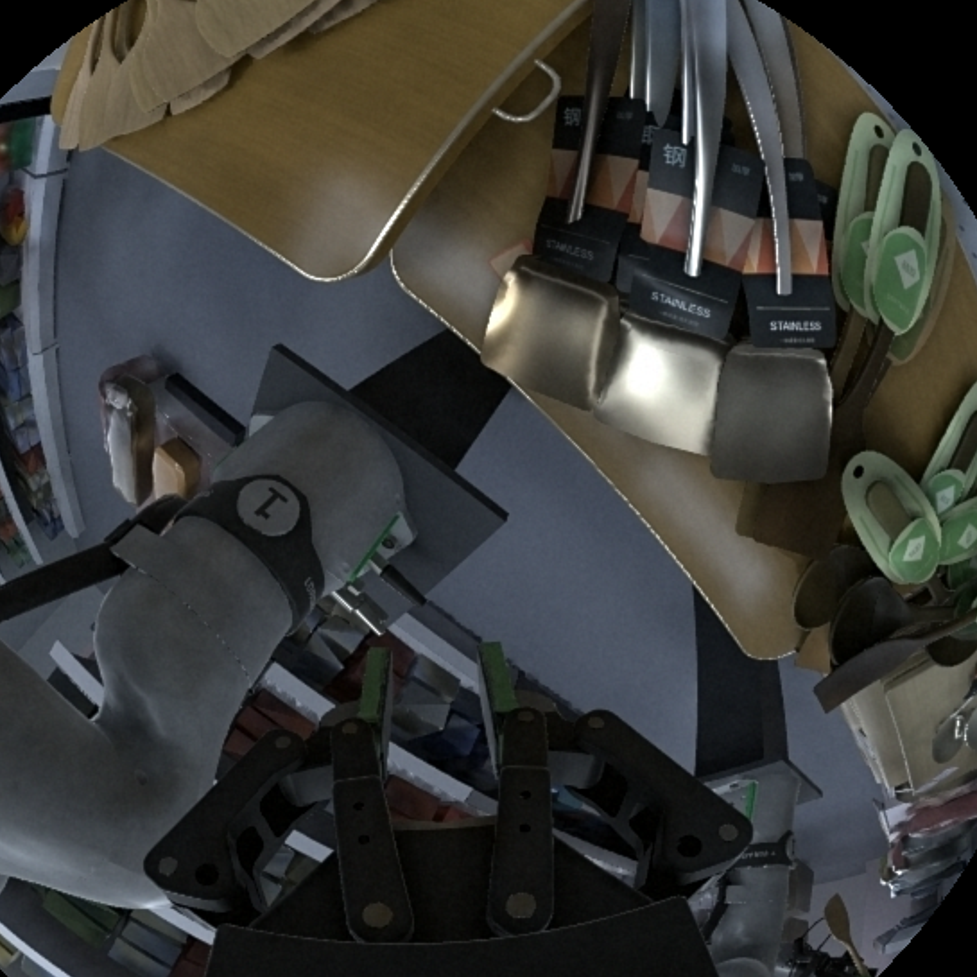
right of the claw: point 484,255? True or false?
True

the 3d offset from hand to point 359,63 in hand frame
About 4.5 centimeters left, 33.4 centimeters up and 11.0 centimeters forward.

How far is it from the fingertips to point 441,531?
I estimate 22.0 centimeters.

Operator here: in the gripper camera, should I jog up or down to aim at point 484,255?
Up.

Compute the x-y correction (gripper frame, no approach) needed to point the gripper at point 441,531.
Aligning the claw with point 441,531 in gripper coordinates takes 1.2 centimeters right and 1.9 centimeters down.

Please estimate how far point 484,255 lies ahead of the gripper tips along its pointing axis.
I'd say 18.9 centimeters.

